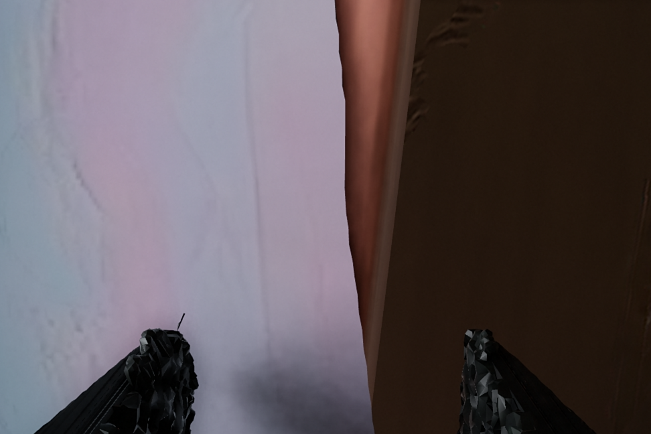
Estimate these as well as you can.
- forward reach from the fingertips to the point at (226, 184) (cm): 2
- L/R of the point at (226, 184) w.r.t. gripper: left
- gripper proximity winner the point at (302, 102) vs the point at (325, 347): point at (325, 347)
